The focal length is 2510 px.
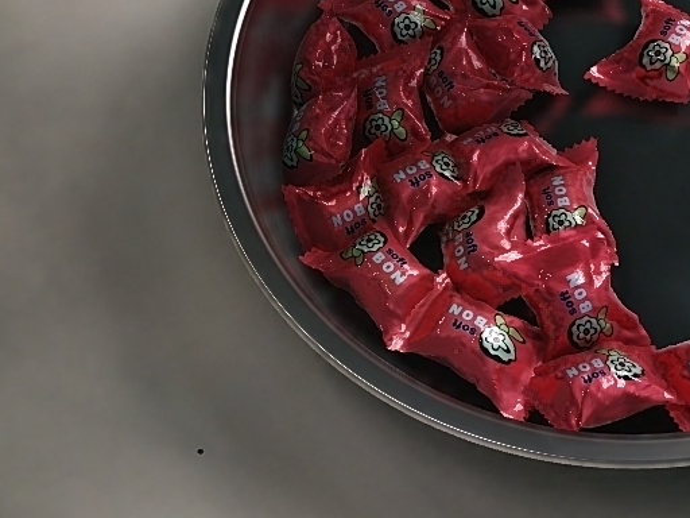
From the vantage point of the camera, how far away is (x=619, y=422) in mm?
679

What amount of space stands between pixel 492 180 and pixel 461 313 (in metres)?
0.045

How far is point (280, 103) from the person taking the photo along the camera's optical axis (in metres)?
0.729

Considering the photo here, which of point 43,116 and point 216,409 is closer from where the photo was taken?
point 216,409

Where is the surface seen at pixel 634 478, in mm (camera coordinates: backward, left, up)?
(-674, -78, -59)

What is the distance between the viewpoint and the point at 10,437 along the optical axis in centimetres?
68.9

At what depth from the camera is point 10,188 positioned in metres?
0.729

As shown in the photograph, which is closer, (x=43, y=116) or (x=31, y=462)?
(x=31, y=462)

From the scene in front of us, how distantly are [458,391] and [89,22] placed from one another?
0.168 m

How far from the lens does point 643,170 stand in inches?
28.31

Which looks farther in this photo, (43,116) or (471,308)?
(43,116)

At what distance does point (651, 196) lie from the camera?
715mm

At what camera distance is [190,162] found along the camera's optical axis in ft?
2.396

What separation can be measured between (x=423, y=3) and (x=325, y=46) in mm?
36

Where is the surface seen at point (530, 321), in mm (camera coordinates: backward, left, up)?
(-696, -51, -17)

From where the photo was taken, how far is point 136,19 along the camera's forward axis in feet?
2.482

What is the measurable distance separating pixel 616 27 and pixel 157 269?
15.5 cm
